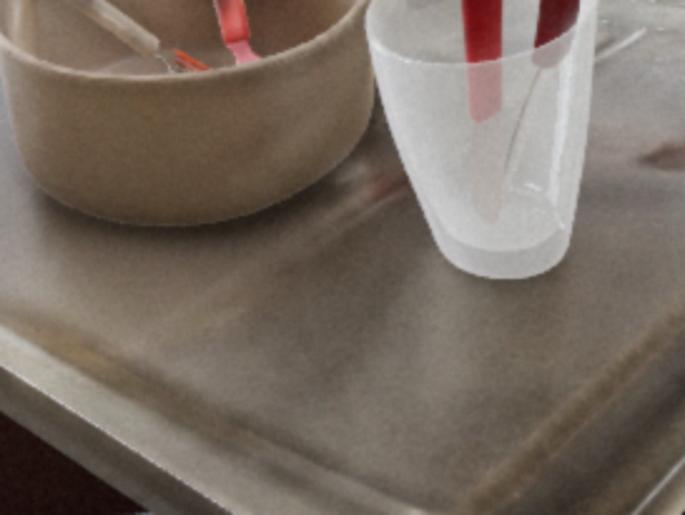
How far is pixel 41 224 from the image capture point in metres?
0.645

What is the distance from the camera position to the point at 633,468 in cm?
49.2

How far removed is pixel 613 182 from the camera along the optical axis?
64.1 centimetres

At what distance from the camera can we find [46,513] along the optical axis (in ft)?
5.943

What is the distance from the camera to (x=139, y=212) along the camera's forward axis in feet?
2.062

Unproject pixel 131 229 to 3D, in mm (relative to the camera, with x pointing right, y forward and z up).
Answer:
(-90, 637, 12)

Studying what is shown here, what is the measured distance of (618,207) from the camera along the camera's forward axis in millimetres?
626

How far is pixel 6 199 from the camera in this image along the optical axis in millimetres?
664

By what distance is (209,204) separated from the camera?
620 millimetres

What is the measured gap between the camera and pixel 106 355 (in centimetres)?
56.9
